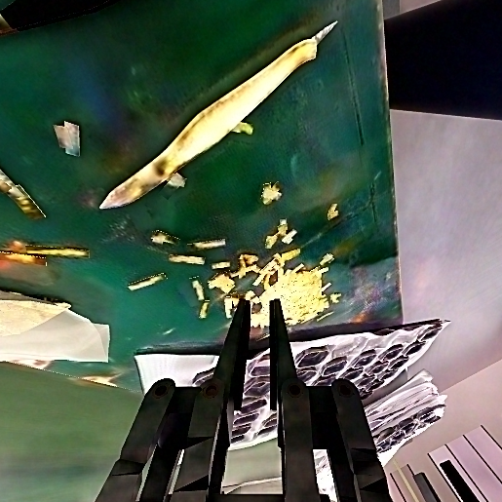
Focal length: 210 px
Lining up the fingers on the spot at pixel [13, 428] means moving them 261 millimetres left and 157 millimetres down.
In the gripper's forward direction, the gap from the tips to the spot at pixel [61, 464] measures 52 millimetres.
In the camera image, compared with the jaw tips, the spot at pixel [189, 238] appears higher.
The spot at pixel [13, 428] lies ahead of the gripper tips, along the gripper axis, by 18 millimetres.
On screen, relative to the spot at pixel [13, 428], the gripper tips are higher.
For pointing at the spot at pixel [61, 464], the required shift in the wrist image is down.
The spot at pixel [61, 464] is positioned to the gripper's left.
